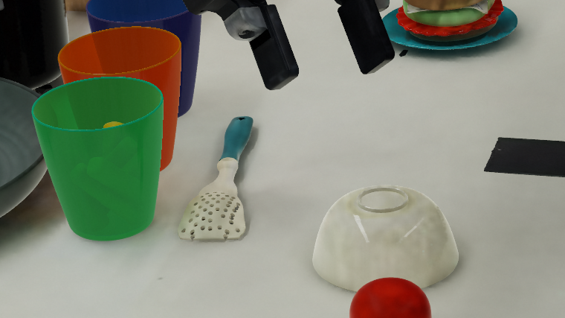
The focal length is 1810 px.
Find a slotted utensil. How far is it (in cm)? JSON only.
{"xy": [218, 194], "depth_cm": 107.5}
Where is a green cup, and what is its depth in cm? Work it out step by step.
Pixel: (90, 176)
Endpoints: (97, 77), (97, 240)
Span in the image = 240 − 77 = 163 px
True span ≈ 10.0 cm
Depth = focal length × true span ÷ span in the image = 1810 × 10.0 ÷ 163 = 111.0 cm
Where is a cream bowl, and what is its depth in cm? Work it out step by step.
Pixel: (346, 252)
Endpoints: (316, 240), (452, 234)
Span in the image = √((452 − 316)² + (240 − 234)²) = 136 px
True span ≈ 7.5 cm
Depth = focal length × true span ÷ span in the image = 1810 × 7.5 ÷ 136 = 99.8 cm
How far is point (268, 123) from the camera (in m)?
1.195
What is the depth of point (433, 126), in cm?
116.7
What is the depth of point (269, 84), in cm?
86.4
